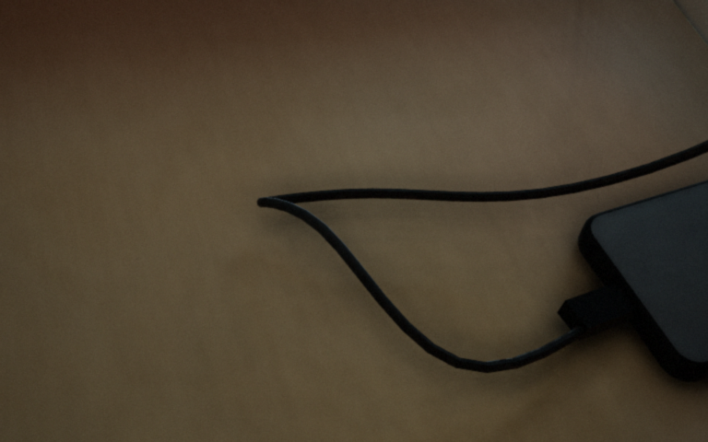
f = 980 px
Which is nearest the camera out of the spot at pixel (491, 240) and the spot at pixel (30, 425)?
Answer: the spot at pixel (30, 425)
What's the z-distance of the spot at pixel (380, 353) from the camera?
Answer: 28.7 cm
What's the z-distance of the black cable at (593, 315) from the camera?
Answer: 29.2 cm
